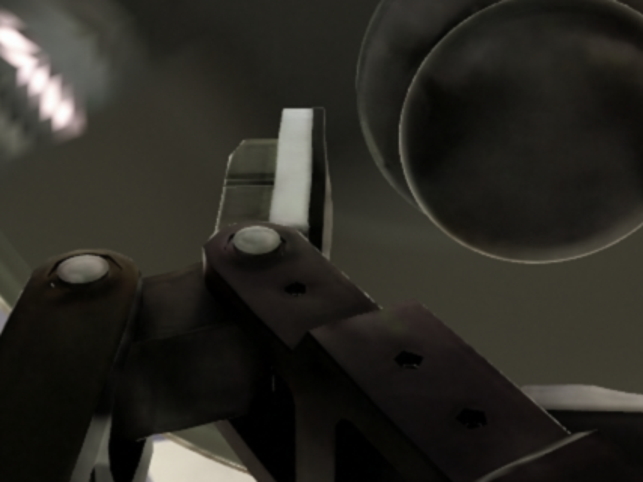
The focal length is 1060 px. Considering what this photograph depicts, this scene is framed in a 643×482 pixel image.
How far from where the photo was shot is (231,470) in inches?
16.17

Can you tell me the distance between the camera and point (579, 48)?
0.505 ft

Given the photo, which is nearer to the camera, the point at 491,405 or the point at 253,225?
the point at 491,405

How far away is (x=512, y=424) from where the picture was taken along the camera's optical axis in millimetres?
88

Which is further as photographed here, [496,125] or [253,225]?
[496,125]

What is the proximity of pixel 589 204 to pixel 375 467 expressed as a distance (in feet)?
0.242

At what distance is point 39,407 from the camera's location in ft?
0.314

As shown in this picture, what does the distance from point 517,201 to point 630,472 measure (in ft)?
0.283

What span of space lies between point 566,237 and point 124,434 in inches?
3.25

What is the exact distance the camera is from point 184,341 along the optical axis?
0.115 metres

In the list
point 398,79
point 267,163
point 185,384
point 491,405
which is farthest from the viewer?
point 398,79

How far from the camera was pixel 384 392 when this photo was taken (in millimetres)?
92

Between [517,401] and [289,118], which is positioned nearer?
[517,401]

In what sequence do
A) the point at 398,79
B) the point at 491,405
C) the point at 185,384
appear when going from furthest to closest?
the point at 398,79, the point at 185,384, the point at 491,405

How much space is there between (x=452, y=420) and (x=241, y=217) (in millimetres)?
54

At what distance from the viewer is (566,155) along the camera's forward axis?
15.7 centimetres

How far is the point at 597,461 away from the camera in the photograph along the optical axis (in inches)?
3.17

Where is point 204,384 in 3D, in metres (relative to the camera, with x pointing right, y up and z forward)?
(-0.013, -0.016, 0.119)

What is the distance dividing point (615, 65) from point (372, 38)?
0.137 ft

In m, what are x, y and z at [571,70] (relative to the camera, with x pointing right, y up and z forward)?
(0.037, 0.025, 0.154)

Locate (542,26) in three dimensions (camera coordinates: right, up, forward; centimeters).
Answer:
(3.2, 3.1, 15.4)

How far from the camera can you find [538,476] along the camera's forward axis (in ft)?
0.260
